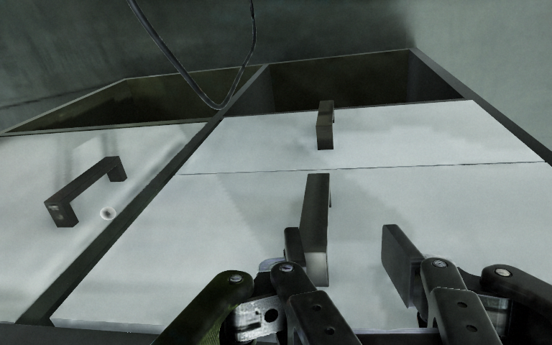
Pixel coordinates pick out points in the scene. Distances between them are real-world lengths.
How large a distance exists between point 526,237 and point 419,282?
115 mm

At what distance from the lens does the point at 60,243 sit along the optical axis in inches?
9.97

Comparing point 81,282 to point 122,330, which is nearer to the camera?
point 122,330

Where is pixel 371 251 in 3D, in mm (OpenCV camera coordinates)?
(57, 47, 197)

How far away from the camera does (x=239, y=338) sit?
11.3cm

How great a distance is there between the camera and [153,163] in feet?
1.198

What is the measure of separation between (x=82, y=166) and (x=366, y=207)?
1.080ft

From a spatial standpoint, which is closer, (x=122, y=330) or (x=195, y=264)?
(x=122, y=330)

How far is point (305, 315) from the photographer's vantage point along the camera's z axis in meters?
0.087

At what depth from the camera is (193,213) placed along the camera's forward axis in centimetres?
25.8

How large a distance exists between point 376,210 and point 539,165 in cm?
14.0

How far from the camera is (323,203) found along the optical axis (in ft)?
0.671

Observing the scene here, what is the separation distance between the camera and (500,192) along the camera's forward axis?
0.762 ft

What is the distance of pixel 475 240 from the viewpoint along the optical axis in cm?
19.4

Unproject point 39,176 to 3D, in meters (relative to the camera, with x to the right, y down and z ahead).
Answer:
(-0.270, 0.005, 0.376)

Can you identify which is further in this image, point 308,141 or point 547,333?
point 308,141

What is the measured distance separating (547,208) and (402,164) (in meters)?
0.102
